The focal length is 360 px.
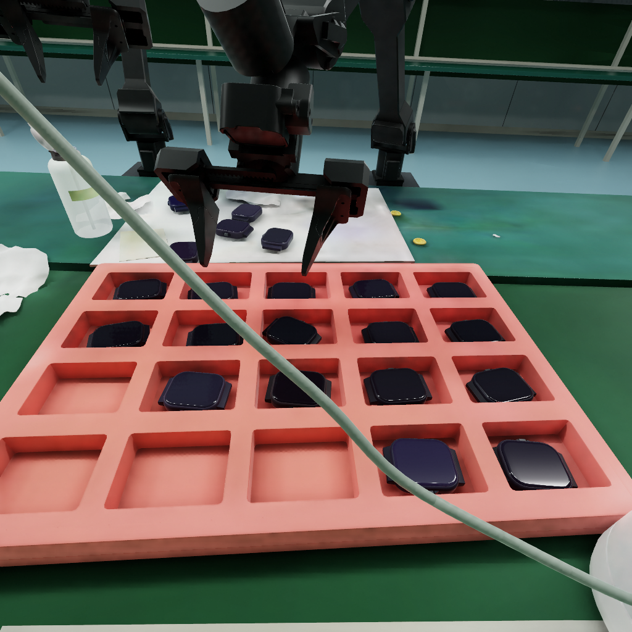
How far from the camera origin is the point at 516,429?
0.326 meters

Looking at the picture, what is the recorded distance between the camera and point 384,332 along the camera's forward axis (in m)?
0.410

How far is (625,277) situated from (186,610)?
684 millimetres

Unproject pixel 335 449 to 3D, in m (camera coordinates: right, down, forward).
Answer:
(0.017, 0.115, 0.313)

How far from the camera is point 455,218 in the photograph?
27.27 inches

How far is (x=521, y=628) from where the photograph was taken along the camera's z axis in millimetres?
236

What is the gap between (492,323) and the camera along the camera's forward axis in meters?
0.446

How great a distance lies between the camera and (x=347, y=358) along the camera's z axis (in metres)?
0.367

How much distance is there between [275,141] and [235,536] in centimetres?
29.3

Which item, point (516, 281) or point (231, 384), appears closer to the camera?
point (231, 384)

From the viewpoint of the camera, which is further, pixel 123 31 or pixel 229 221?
pixel 229 221

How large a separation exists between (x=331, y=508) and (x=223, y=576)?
3.43 inches

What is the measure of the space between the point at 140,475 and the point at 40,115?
0.859ft

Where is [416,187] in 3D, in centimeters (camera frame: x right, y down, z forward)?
(22.5, -28.7, 81.1)

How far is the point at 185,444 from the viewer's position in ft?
1.010

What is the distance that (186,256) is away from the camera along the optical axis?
510 mm

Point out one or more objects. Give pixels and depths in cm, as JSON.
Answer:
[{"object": "pale cord", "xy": [561, 566], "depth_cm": 16.8}]

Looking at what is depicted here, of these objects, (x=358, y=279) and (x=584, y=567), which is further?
(x=358, y=279)
